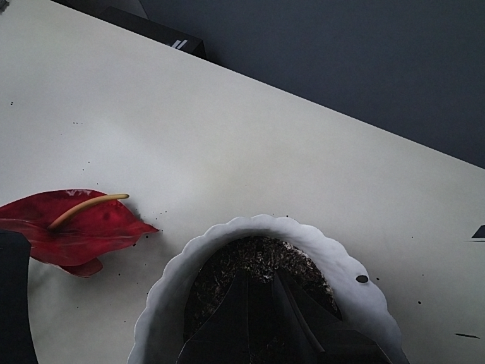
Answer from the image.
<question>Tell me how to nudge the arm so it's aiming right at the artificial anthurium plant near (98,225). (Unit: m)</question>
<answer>0.144 meters left and 0.027 meters up should do it.</answer>
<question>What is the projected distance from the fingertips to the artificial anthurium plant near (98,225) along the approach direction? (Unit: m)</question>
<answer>Roughly 0.027 meters.</answer>
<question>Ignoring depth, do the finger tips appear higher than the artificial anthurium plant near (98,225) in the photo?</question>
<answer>No.</answer>
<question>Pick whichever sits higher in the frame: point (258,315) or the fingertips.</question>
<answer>In the frame, the fingertips appear higher than point (258,315).</answer>
